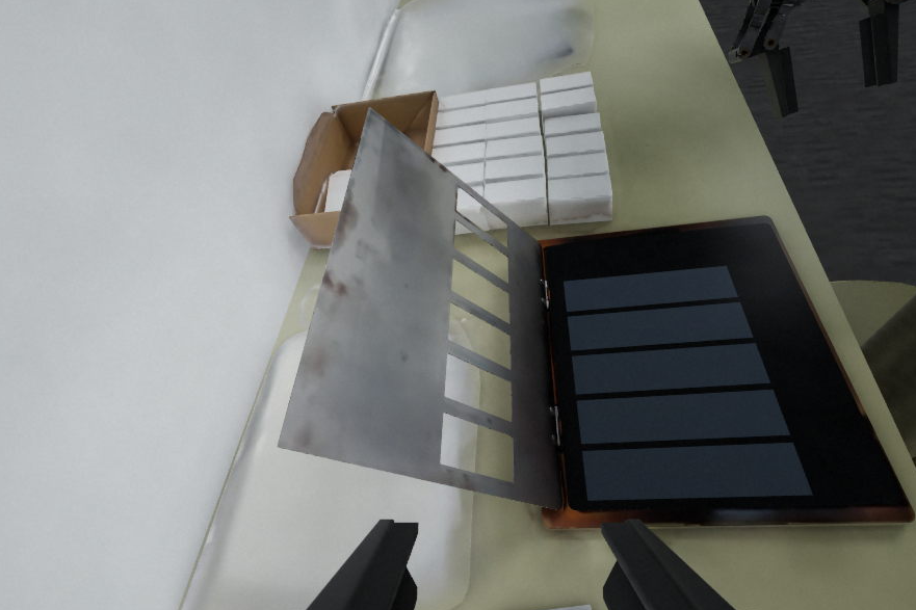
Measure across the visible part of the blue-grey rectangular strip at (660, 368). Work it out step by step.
True span ≈ 17.1 cm
Opposite edges: (573, 374), (763, 363)
Span in pixels = √((763 - 573)² + (374 - 363)²) = 190 px
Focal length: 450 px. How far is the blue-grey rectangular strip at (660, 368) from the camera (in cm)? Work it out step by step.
Distance from the camera = focal length × true span / span in pixels = 450 × 17.1 / 190 = 40.5 cm
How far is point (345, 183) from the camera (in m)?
0.639
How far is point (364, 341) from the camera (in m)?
0.287
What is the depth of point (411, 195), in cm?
38.2
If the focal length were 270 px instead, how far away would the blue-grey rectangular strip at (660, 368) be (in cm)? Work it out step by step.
Distance from the camera = focal length × true span / span in pixels = 270 × 17.1 / 190 = 24.3 cm
